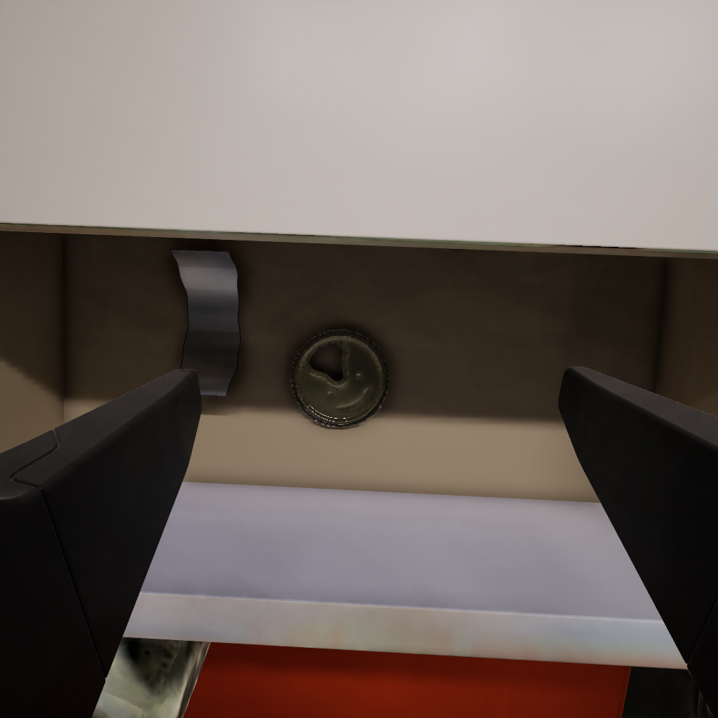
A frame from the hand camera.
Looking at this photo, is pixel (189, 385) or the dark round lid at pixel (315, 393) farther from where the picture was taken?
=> the dark round lid at pixel (315, 393)
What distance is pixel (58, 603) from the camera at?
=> That's 0.066m.
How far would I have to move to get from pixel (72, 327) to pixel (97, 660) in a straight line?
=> About 0.245m, straight-line.
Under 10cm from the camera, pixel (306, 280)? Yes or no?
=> No.
